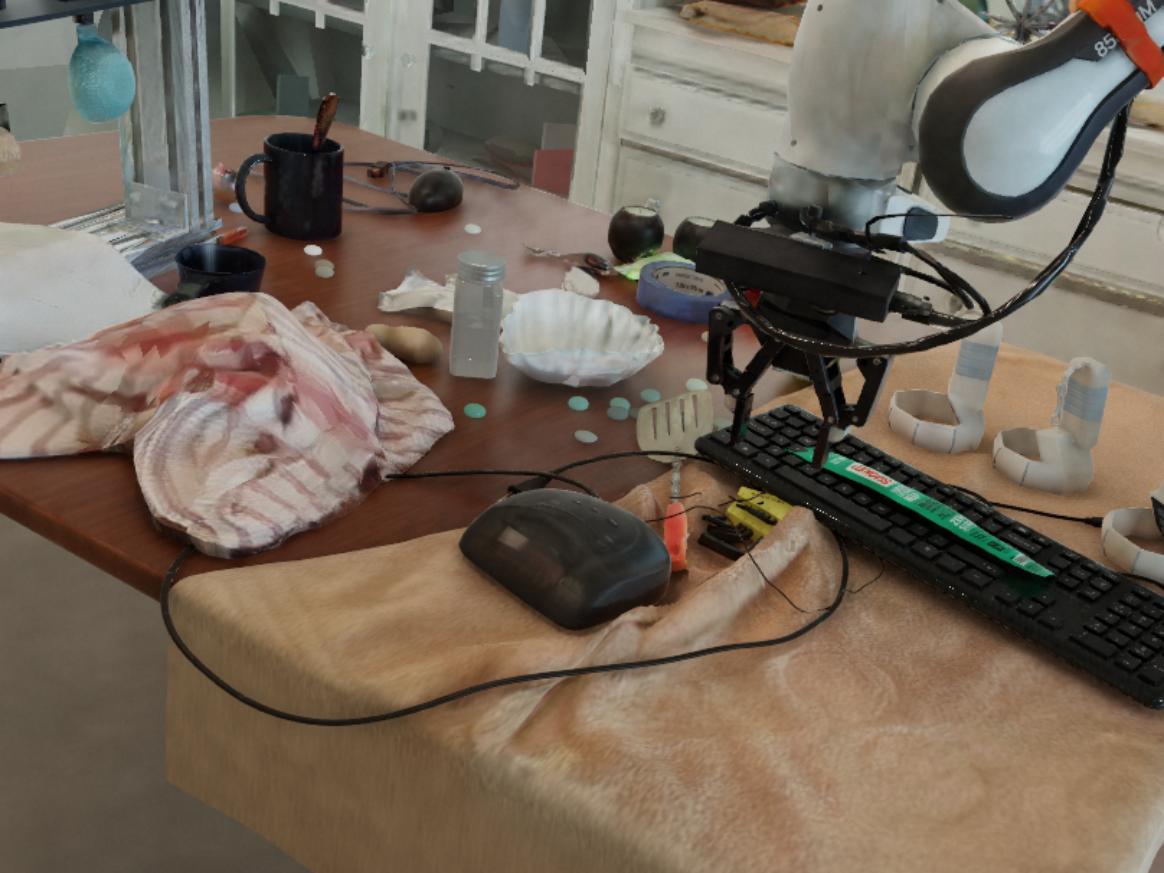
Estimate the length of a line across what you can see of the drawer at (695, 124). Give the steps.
Real size ≈ 14.9 cm
Edge pixels: (687, 156), (707, 83)
Size in the image = √((707 − 687)² + (156 − 83)²) = 76 px
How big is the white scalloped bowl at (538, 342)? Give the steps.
Real size ≈ 15.1 cm
Edge pixels: (501, 326), (659, 355)
Size in the image = √((659 − 501)² + (355 − 326)²) = 161 px
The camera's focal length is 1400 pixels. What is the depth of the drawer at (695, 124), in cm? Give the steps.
Depth = focal length × real size ÷ size in the image = 1400 × 14.9 ÷ 76 = 274.5 cm
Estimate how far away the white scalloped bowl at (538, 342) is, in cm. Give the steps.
Depth = focal length × real size ÷ size in the image = 1400 × 15.1 ÷ 161 = 131.3 cm
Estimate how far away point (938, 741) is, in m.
0.915
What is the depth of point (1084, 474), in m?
1.288
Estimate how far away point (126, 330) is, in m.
1.102
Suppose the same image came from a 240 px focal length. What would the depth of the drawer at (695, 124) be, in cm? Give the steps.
Depth = focal length × real size ÷ size in the image = 240 × 14.9 ÷ 76 = 47.1 cm
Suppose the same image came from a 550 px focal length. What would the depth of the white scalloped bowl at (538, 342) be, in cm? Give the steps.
Depth = focal length × real size ÷ size in the image = 550 × 15.1 ÷ 161 = 51.6 cm
